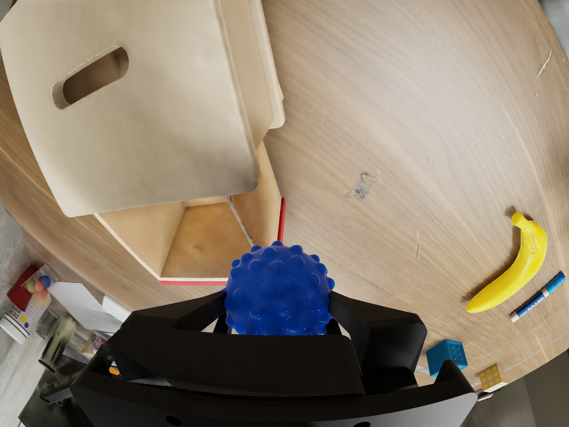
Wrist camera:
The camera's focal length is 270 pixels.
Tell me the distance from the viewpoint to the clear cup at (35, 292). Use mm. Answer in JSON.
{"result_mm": 463}

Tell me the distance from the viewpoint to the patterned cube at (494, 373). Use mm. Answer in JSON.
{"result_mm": 455}

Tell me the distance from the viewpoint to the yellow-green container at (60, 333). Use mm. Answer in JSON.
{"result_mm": 638}

